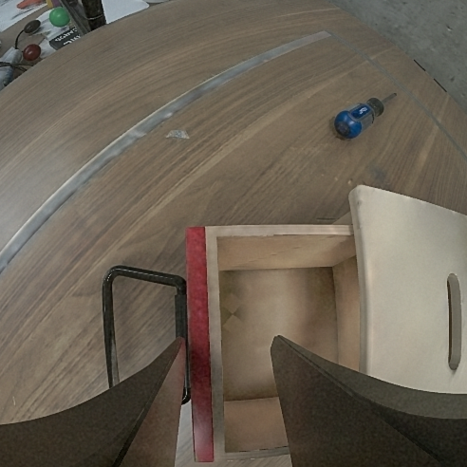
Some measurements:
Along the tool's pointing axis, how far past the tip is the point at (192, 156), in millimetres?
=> 185 millimetres.
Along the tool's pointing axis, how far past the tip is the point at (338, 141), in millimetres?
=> 226 millimetres.
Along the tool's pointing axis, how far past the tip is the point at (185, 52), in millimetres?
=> 331 millimetres.
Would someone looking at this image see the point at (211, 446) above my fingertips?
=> No.
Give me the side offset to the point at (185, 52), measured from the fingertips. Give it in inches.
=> 1.5 inches left.
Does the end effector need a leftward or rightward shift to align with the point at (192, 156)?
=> Left.
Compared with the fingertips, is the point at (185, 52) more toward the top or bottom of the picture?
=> Top.
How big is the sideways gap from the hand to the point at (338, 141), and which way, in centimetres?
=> 14.3 centimetres right.
